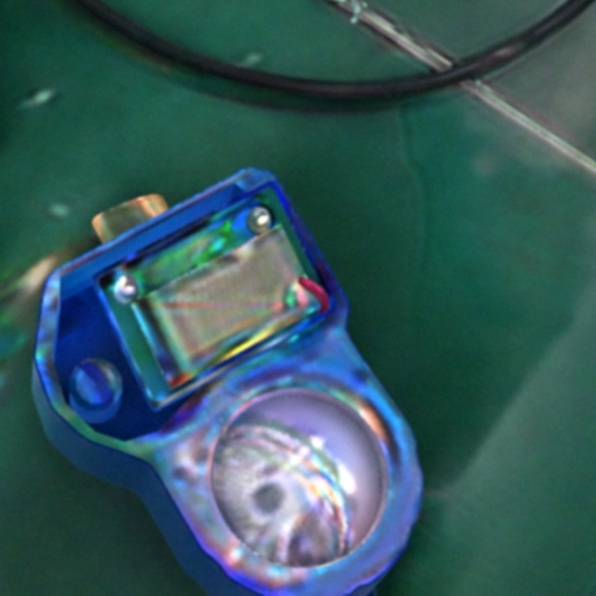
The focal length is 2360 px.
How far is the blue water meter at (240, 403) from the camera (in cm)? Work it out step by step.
True size ≈ 10.4 cm
Opposite edges: (94, 476), (354, 347)
Size in the image = √((354 - 94)² + (476 - 347)²) = 290 px
Depth = focal length · true size / size in the image = 2360 · 10.4 / 290 = 84.6 cm
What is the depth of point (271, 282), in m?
0.779
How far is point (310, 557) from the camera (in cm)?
77.6
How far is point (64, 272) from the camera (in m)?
0.781
